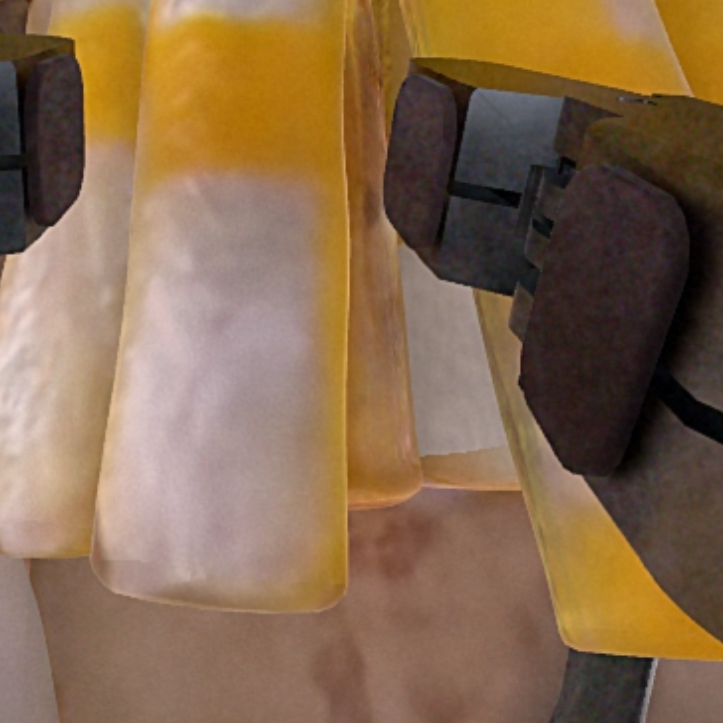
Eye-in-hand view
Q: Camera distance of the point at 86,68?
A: 21.0 cm.
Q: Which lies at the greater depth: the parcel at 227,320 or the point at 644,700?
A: The point at 644,700.
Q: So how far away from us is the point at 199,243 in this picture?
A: 15.8 cm.
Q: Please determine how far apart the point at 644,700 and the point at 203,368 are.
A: 22.9 cm.
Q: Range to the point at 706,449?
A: 6.3 cm.
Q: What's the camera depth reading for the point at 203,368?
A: 15.3 cm.
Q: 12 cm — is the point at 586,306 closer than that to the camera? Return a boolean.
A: True
